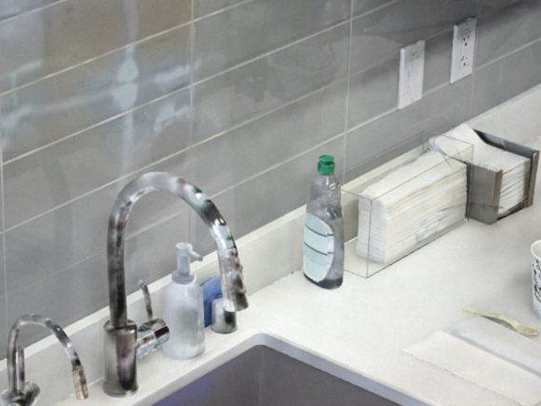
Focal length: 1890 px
Input: So how far away from us is the folded white sheet near <500, 358> in this picture, in m? Use a full sentence.
Output: Looking through the camera, the folded white sheet near <500, 358> is about 2.98 m away.
Input: depth of the steel napkin holder near <486, 196>
Measure in m. Use a full sentence.
Output: From the look of it, the steel napkin holder near <486, 196> is 3.40 m from the camera.
Input: Can you tell how far the dish soap bottle near <320, 239> is from the camera, in m? Use a full sentence.
Output: The depth of the dish soap bottle near <320, 239> is 3.14 m.
